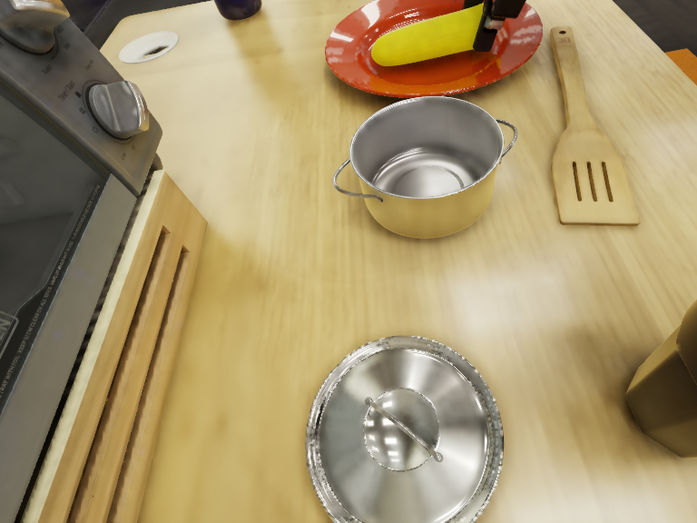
- What's the depth to the wooden slotted spatula @ (584, 138) in inches? Roughly is fine. Don't use digits.
- twelve inches
- If you measured from the camera, would pixel (193, 61) or the metal pot @ (434, 140) be closer?
- the metal pot @ (434, 140)
- In the actual world, the wooden slotted spatula @ (584, 138) is how far from the silver pot lid @ (391, 409) in inches? Roughly is fine. Don't use digits.
- eleven inches
- Kindly provide the distance between the metal pot @ (434, 140) and pixel (393, 490). (in inches) Roughly is fine. Don't use digits.
- eleven inches
- Check whether the distance from the camera to the silver pot lid @ (391, 409) is below 5 inches.
- no
